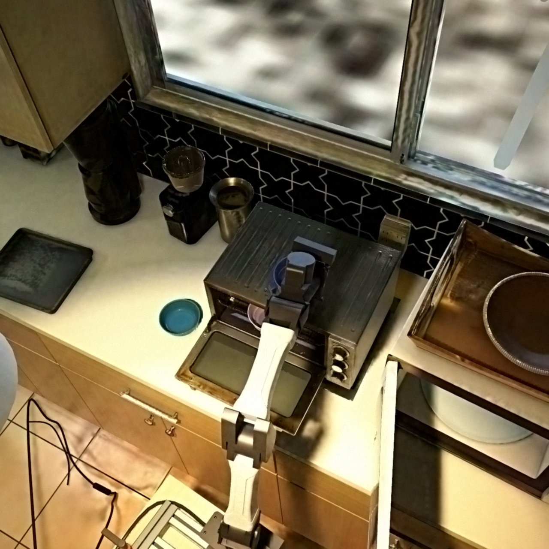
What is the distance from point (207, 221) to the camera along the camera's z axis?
1.953 meters

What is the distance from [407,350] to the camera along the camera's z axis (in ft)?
4.493

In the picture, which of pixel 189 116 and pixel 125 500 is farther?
pixel 125 500

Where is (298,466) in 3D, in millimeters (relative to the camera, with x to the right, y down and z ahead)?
(63, 499, 1625)

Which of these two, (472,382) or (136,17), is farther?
(136,17)

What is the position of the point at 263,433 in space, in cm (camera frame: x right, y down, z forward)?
(-1.9, 28.7, 112.8)

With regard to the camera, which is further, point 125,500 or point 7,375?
point 125,500

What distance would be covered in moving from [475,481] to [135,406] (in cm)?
102.9

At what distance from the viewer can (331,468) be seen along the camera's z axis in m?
1.532

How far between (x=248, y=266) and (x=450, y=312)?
50.4cm

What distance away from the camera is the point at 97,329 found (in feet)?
5.891

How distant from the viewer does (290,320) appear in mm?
1216

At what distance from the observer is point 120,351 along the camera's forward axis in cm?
175.0

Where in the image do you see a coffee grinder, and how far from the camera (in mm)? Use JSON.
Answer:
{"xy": [185, 210], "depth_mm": 1827}

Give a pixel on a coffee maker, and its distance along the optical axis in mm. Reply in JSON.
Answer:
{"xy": [109, 152], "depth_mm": 1826}

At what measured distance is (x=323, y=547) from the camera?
229.6 cm

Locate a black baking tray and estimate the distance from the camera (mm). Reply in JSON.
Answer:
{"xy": [53, 273], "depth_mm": 1915}

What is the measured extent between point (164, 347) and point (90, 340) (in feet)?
0.705

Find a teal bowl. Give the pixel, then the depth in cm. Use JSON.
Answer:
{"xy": [181, 319], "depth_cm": 179.5}

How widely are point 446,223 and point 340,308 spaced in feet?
1.268

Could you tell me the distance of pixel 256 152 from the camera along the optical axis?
178.0cm
